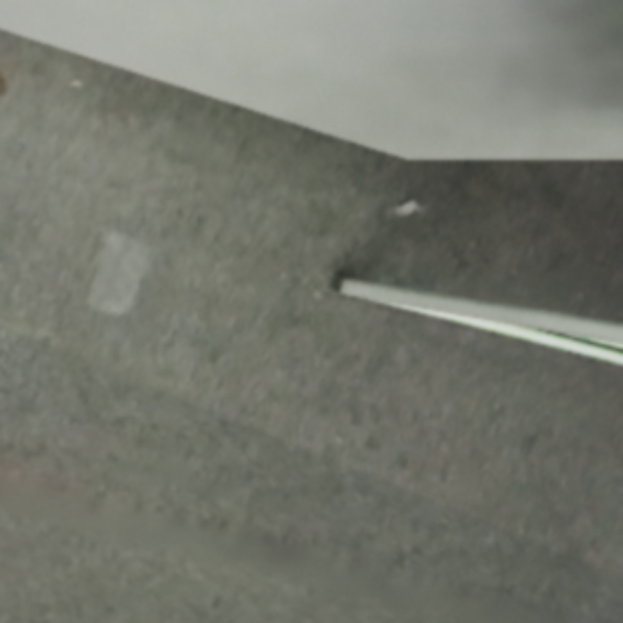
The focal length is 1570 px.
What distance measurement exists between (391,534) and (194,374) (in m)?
0.25

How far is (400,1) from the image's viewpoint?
757 mm

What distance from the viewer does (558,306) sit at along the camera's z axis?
1529 mm

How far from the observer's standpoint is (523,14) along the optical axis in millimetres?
721

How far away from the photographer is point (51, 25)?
1080 millimetres

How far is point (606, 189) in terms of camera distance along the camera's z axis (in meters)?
1.54

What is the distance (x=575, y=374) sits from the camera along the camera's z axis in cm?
154.5

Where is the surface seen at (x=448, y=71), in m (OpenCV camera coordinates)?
(0.079, -0.138, 0.897)

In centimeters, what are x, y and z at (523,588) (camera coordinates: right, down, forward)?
(20.8, 27.3, 153.9)

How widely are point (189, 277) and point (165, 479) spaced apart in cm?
17.4

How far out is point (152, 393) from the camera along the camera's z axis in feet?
4.43

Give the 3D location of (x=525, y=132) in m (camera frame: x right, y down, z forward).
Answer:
(0.142, -0.119, 1.038)

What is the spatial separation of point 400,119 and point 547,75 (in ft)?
0.91

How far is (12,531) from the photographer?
130.6 centimetres

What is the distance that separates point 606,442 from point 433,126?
57.4 cm

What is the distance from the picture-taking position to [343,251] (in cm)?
141.8

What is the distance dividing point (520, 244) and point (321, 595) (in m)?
0.38
